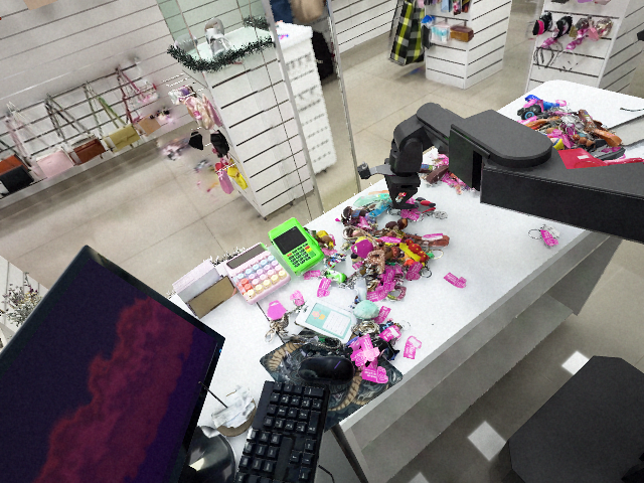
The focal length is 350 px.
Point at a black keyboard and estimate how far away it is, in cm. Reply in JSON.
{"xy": [300, 437], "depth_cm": 58.1}
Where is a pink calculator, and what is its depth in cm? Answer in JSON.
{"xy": [258, 284], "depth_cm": 81.0}
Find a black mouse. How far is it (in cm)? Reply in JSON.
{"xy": [330, 372], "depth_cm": 62.4}
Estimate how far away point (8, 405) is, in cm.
37.2
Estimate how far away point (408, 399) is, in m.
0.983
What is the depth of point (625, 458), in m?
1.123
